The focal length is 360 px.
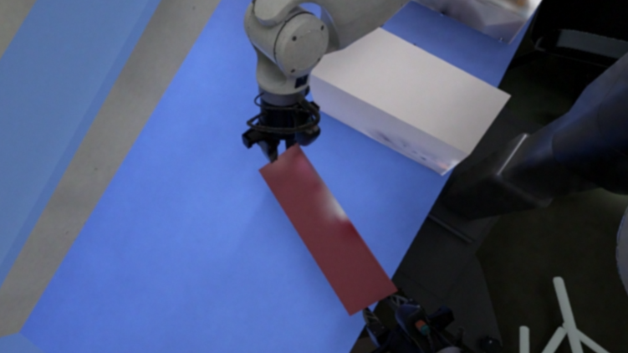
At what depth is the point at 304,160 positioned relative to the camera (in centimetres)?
64.6

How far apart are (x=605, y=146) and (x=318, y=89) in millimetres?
413

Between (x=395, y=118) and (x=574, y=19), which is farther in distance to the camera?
(x=574, y=19)

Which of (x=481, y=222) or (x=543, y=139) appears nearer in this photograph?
(x=543, y=139)

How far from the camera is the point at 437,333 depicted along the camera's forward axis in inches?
19.64

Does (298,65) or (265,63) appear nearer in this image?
(298,65)

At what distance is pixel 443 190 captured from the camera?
1.265 meters

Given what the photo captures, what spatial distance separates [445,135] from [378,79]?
13.7 cm

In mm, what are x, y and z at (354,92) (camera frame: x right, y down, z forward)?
(64, -135, 598)

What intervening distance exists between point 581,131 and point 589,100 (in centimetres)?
5.3

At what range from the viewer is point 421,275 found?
1298 mm

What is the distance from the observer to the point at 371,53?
60.6 centimetres

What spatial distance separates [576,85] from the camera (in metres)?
1.351

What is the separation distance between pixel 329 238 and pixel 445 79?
12.32 inches

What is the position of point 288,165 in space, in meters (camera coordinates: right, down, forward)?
(-0.047, -0.019, 0.647)

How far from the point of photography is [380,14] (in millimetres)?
464

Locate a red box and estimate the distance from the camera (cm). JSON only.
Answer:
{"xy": [297, 186], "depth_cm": 63.8}

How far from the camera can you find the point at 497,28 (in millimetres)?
732
